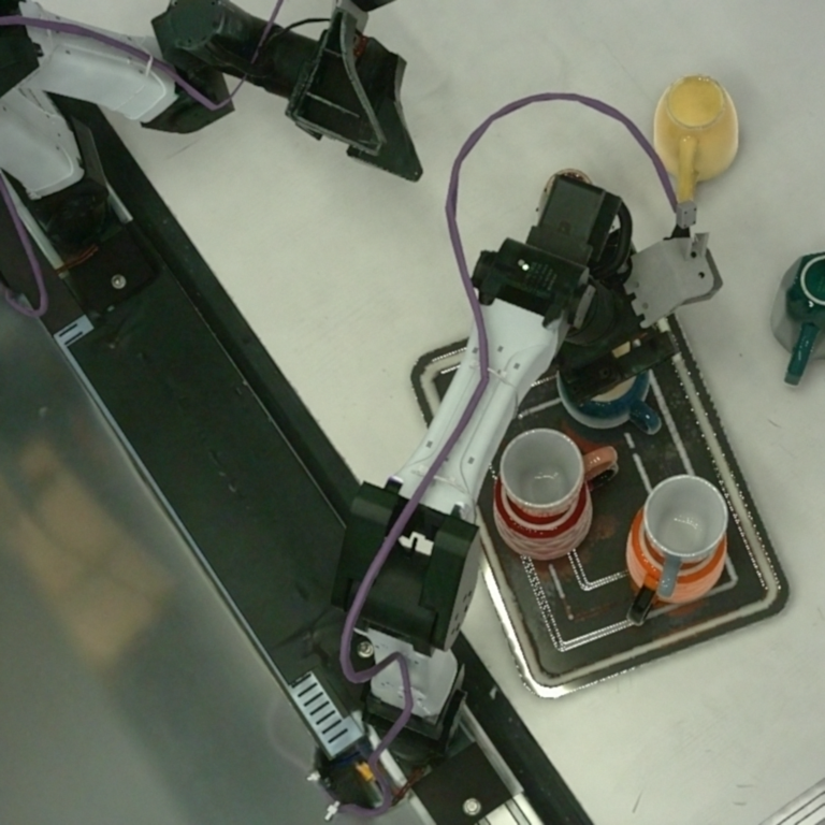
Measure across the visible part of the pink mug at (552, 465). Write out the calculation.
Real span ~ 6.9 cm
Edge pixels: (522, 433), (578, 491)
Span in the image = sqrt((578 - 522)**2 + (491 - 433)**2) = 81 px
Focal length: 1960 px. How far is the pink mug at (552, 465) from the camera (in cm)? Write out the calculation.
Distance = focal length * real span / span in the image = 1960 * 6.9 / 81 = 167.0 cm
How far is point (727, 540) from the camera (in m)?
1.808
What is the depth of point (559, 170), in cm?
192.2
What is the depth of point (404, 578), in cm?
141.9
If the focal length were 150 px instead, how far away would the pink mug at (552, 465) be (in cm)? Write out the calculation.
Distance = focal length * real span / span in the image = 150 * 6.9 / 81 = 12.8 cm
